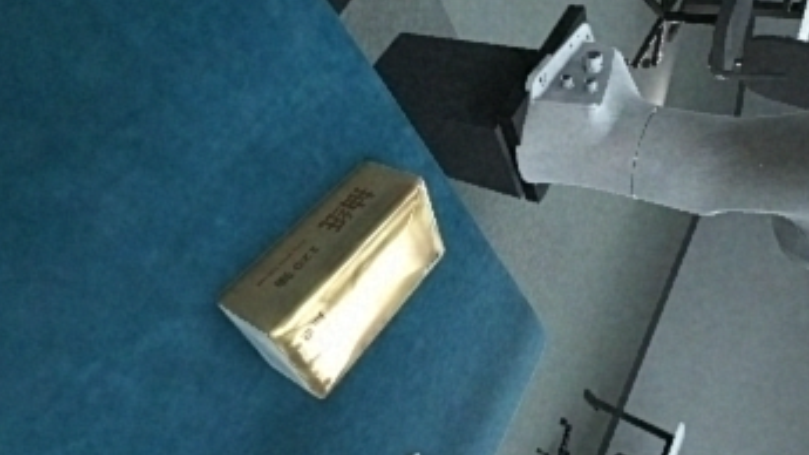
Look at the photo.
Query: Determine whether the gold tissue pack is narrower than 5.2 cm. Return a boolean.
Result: false
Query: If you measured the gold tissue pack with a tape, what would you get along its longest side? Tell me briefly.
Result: The object referred to as the gold tissue pack is roughly 16.6 cm long.
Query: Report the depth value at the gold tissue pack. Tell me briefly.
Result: The distance between the lens and the gold tissue pack is 34.3 cm.
